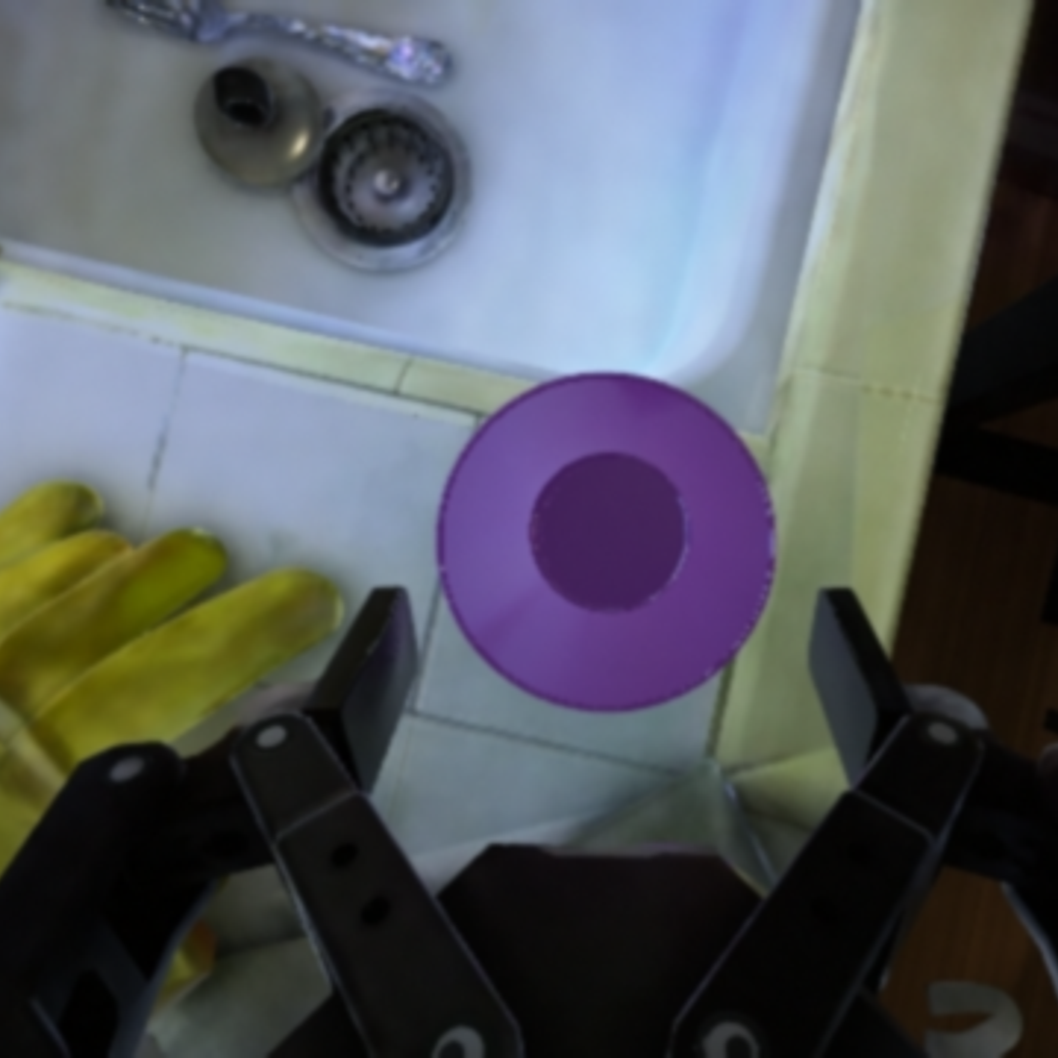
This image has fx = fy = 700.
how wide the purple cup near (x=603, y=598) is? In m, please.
0.078 m
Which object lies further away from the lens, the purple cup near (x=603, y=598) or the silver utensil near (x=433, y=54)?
the silver utensil
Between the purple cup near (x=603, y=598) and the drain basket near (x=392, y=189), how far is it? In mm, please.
351 mm
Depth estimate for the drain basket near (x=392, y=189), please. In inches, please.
17.7 in
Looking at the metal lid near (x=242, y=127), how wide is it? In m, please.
0.073 m
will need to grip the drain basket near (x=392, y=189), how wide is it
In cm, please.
8.1 cm
